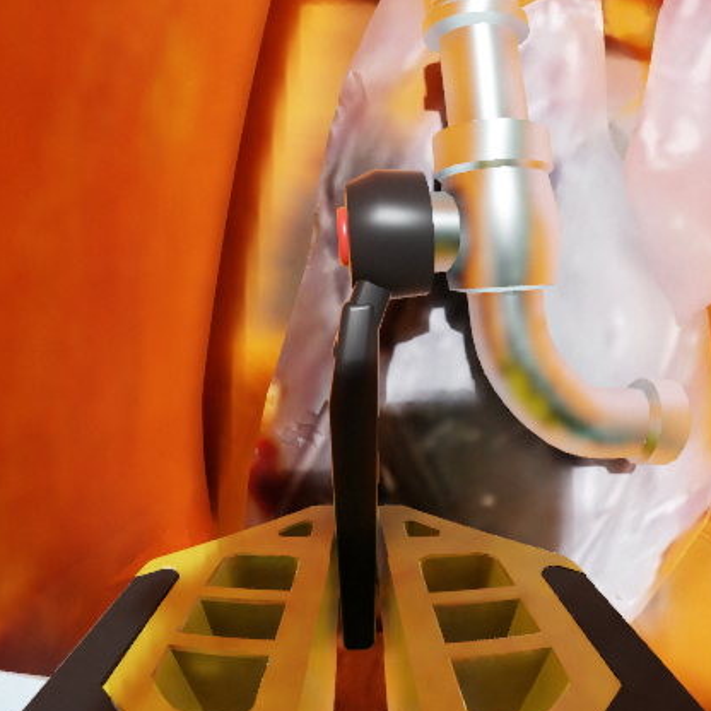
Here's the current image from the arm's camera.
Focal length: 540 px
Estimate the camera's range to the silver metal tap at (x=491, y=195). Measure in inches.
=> 2.8 inches
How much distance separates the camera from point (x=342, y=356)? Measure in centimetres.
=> 7.5 centimetres
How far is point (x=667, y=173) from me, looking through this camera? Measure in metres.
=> 0.088 metres
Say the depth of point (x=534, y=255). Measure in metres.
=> 0.071 metres
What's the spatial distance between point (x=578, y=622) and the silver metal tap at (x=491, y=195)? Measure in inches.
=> 2.2 inches
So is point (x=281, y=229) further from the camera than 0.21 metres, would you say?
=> nope
